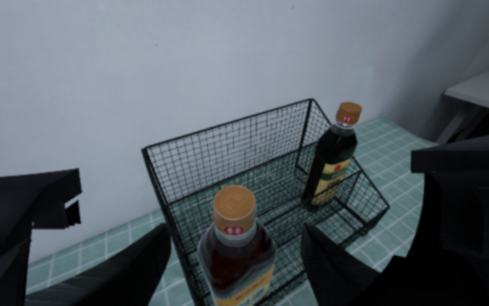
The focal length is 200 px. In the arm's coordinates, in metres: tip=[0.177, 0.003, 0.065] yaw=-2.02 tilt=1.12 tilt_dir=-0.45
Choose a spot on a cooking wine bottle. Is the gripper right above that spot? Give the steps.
Cooking wine bottle: pixel (228, 270)
Spot straight below the gripper: (237, 276)
Gap right in the picture ~ -0.008 m
Gap up in the picture ~ 0.003 m
Picture right, in the arm's axes = (cos(yaw), sin(yaw)) = (cos(-2.02), sin(-2.02)) = (-0.434, -0.901)
Picture up, in the arm's axes = (-sin(yaw), cos(yaw)) = (0.901, -0.434)
Move = gap right * picture right + gap up * picture up = -0.008 * (-0.434, -0.901) + 0.003 * (0.901, -0.434) = (0.006, 0.006) m
Goal = tip + move = (0.177, 0.003) + (0.006, 0.006) = (0.183, 0.009) m
Distance to move = sqrt(0.006**2 + 0.006**2) = 0.008 m
Lined up (within 0.02 m)? 0.008 < 0.02, so yes
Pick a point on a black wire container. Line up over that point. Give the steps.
Black wire container: pixel (200, 298)
Spot straight below the gripper: (237, 276)
Gap right in the picture ~ -0.064 m
Gap up in the picture ~ 0.030 m (as if seen from straight overhead; perspective puts the point's pixel below the landing spot)
Picture right, in the arm's axes = (cos(yaw), sin(yaw)) = (cos(-2.02), sin(-2.02)) = (-0.434, -0.901)
Picture up, in the arm's axes = (-sin(yaw), cos(yaw)) = (0.901, -0.434)
Move = gap right * picture right + gap up * picture up = -0.064 * (-0.434, -0.901) + 0.030 * (0.901, -0.434) = (0.055, 0.045) m
Goal = tip + move = (0.177, 0.003) + (0.055, 0.045) = (0.232, 0.048) m
Distance to move = sqrt(0.055**2 + 0.045**2) = 0.071 m
Lined up before the move (within 0.02 m)? 0.071 >= 0.02, so no
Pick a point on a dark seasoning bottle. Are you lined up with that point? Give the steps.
Dark seasoning bottle: pixel (336, 141)
Spot straight below the gripper: (237, 276)
Gap right in the picture ~ 0.155 m
Gap up in the picture ~ 0.199 m
Picture right, in the arm's axes = (cos(yaw), sin(yaw)) = (cos(-2.02), sin(-2.02)) = (-0.434, -0.901)
Picture up, in the arm's axes = (-sin(yaw), cos(yaw)) = (0.901, -0.434)
Move = gap right * picture right + gap up * picture up = 0.155 * (-0.434, -0.901) + 0.199 * (0.901, -0.434) = (0.112, -0.226) m
Goal = tip + move = (0.177, 0.003) + (0.112, -0.226) = (0.289, -0.223) m
Distance to move = sqrt(0.112**2 + (-0.226)**2) = 0.252 m
Lined up (within 0.02 m)? 0.252 >= 0.02, so no
